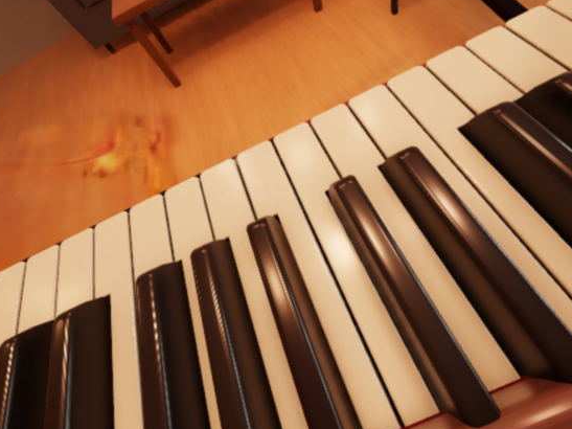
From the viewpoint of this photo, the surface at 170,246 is 5 inches away.
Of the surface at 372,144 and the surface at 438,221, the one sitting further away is the surface at 372,144.
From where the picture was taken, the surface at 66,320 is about 4 inches away.
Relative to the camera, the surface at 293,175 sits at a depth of 5 inches.
